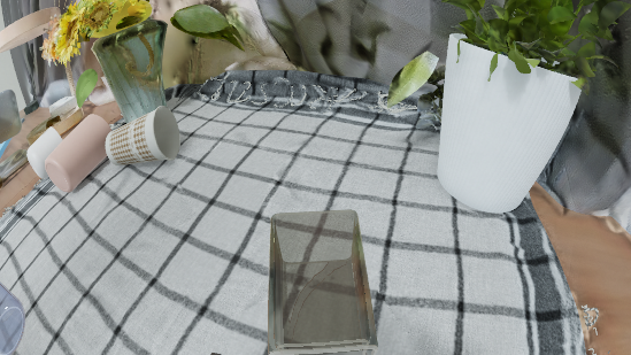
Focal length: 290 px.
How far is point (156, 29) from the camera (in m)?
0.352
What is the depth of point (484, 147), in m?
0.228
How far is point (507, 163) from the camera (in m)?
0.224
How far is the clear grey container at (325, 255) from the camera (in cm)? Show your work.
Actual size: about 5.4 cm
Edges: (267, 296), (369, 290)
Size in the image = sqrt((369 - 267)^2 + (296 - 290)^2) = 102 px
Distance = focal length * actual size / size in the image = 290 * 5.4 / 102 = 15.4 cm
